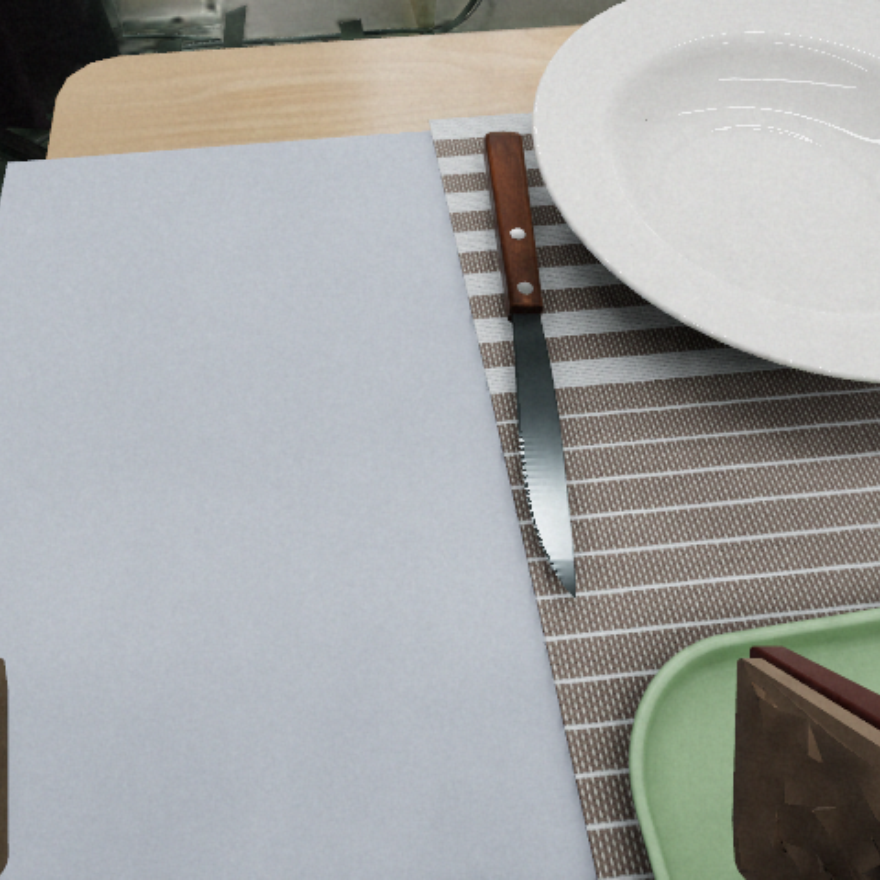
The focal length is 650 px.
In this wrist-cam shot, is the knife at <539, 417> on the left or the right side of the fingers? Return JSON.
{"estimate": "right"}
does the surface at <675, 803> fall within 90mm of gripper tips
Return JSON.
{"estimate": false}
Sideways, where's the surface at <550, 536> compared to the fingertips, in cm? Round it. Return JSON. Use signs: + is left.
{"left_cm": -6}
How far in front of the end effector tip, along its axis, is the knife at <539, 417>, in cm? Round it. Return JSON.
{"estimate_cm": 16}
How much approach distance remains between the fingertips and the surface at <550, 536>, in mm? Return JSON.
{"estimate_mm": 145}
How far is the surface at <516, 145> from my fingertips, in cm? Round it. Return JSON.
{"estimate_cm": 28}
